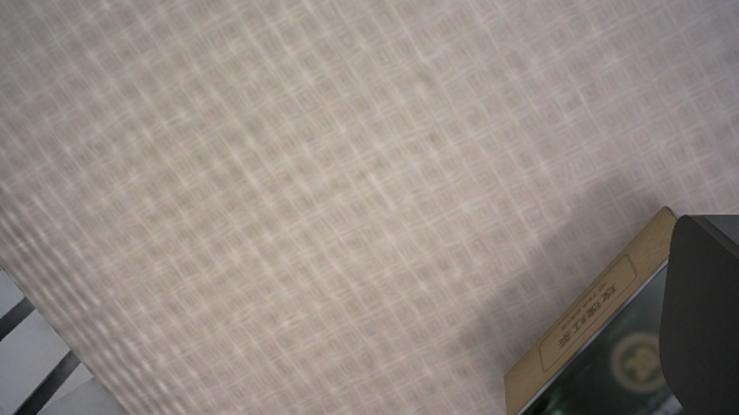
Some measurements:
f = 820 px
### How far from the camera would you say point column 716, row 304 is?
8.7 cm

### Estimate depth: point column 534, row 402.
28.6 cm

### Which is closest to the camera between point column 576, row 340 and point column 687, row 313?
Point column 687, row 313

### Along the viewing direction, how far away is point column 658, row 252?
27.4 cm

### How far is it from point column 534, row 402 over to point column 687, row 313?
20.0 cm

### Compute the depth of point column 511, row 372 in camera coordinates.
31.7 cm

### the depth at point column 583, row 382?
28.2 cm

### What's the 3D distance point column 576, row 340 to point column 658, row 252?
4.1 cm

